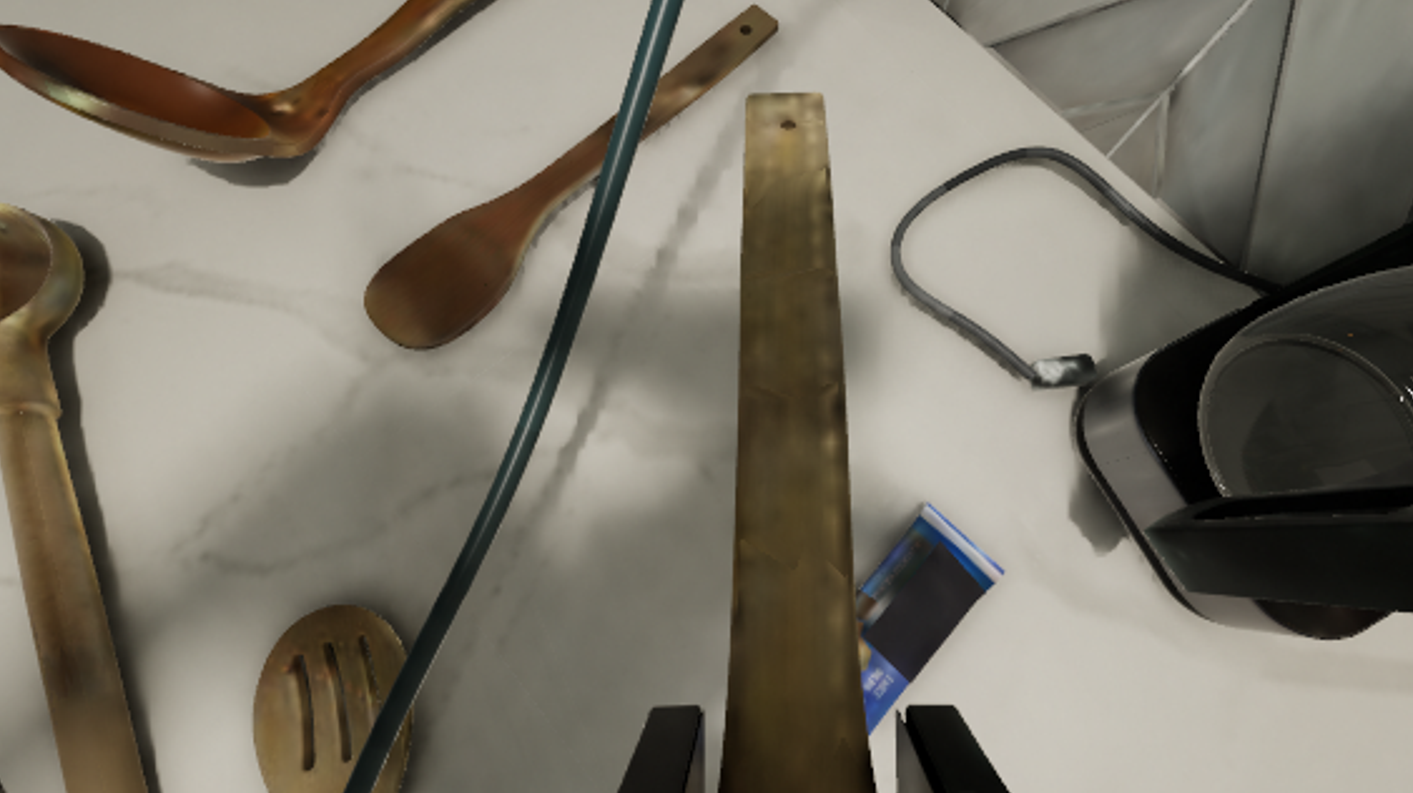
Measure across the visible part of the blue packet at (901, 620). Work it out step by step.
Physical size ≈ 4.4 cm
Edge pixels: (860, 586), (936, 649)
Apparent size = √((936 - 860)² + (649 - 586)²) = 99 px
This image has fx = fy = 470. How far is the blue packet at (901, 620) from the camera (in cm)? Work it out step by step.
Distance = focal length · physical size / apparent size = 470 · 4.4 / 99 = 20.9 cm
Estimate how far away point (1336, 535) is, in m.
0.130
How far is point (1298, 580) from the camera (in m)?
0.146
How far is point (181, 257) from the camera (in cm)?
25.4
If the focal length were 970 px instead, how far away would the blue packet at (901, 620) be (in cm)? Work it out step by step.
Distance = focal length · physical size / apparent size = 970 · 4.4 / 99 = 43.1 cm
